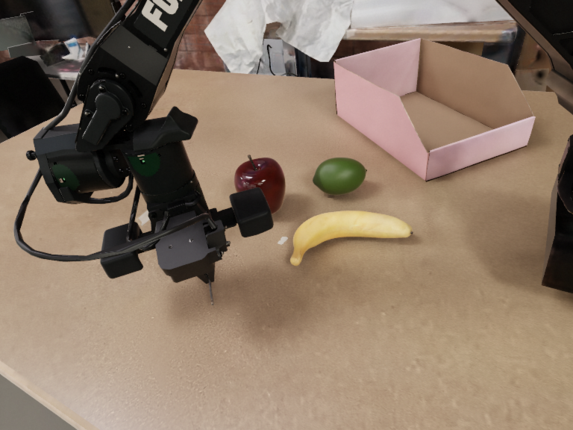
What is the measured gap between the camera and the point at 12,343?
45.2 cm

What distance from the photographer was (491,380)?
351mm

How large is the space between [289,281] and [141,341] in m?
0.18

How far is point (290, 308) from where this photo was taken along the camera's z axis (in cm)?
44.2

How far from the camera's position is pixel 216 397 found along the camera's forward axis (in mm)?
370

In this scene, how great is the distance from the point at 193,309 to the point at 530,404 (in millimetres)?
352

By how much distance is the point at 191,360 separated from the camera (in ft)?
1.33

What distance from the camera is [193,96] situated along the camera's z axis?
3.379 ft

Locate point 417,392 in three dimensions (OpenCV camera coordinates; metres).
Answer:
(0.121, 0.164, 0.351)

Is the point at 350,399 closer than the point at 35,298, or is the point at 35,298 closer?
the point at 350,399

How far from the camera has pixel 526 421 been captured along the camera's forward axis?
0.32 meters

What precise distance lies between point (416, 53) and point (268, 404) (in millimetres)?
755

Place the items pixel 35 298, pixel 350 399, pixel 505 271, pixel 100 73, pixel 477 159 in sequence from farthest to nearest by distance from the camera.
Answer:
pixel 477 159
pixel 35 298
pixel 505 271
pixel 350 399
pixel 100 73

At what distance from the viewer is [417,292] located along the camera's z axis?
0.44m

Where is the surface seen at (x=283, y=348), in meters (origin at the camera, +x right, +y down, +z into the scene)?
(-0.003, 0.141, 0.403)

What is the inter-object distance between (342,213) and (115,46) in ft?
1.08

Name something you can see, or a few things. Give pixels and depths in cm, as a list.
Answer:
- pink box (417, 88): 86.3 cm
- green lime (345, 170): 56.2 cm
- yellow banana (342, 225): 50.4 cm

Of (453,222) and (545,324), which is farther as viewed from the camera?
(453,222)
